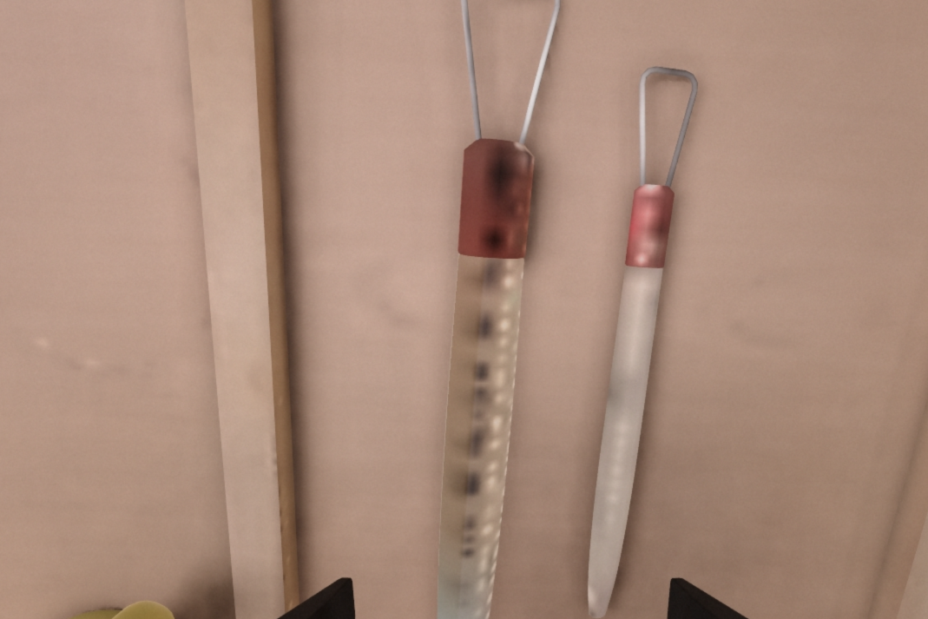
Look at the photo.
**Question:** Which way and how far, horizontally and vertically, to line the fingers up with point (691, 405) (cm)? Reply in plain English.
**Answer:** 7 cm to the right and 2 cm up, then it's aligned.

**Question:** In image terms, is point (11, 478) left of the end effector? (Y/N)
**Answer:** Y

**Question:** Guess how far point (68, 585) is from the lens. Give it in cm. Answer in a sentence.
**Answer:** I'd estimate 23 cm.

**Question:** how much left or right till im lined up with point (68, 585)
Give it in cm. Tell me briefly.
**Answer:** Roughly 19 cm to the left.

